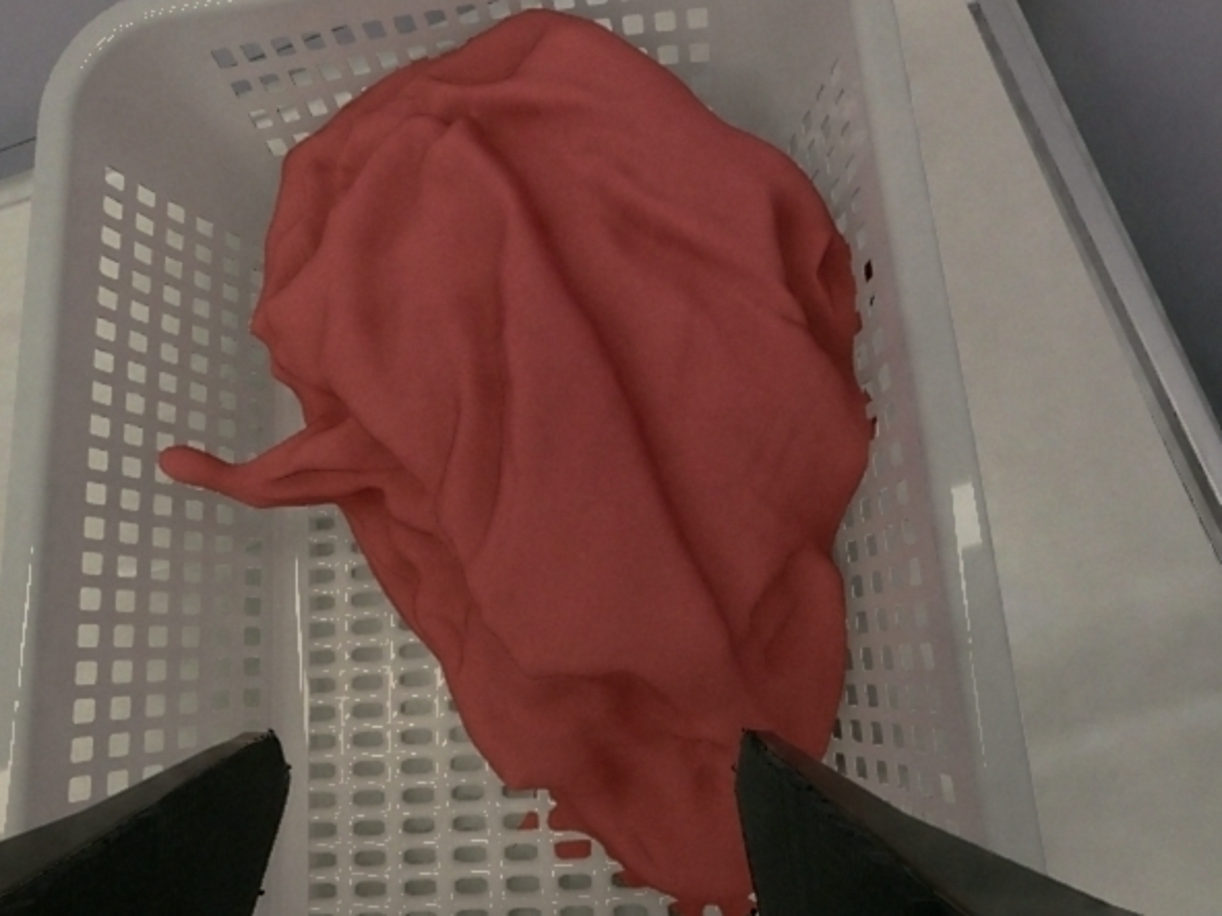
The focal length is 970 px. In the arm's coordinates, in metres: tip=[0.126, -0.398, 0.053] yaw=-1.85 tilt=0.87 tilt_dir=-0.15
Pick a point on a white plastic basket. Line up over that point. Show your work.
White plastic basket: pixel (768, 17)
Spot straight below the gripper: (620, 688)
Gap right in the image ~ 0.051 m
Gap up in the image ~ 0.208 m
Image right, in the arm's axes = (cos(yaw), sin(yaw)) = (cos(-1.85), sin(-1.85)) = (-0.276, -0.961)
Image up, in the arm's axes = (-sin(yaw), cos(yaw)) = (0.961, -0.276)
Move = gap right * image right + gap up * image up = 0.051 * (-0.276, -0.961) + 0.208 * (0.961, -0.276) = (0.186, -0.106) m
Target = tip + move = (0.126, -0.398) + (0.186, -0.106) = (0.312, -0.504) m
Length of the move = sqrt(0.186**2 + (-0.106)**2) = 0.214 m
Lined up to begin with (within 0.02 m)? 0.214 >= 0.02, so no
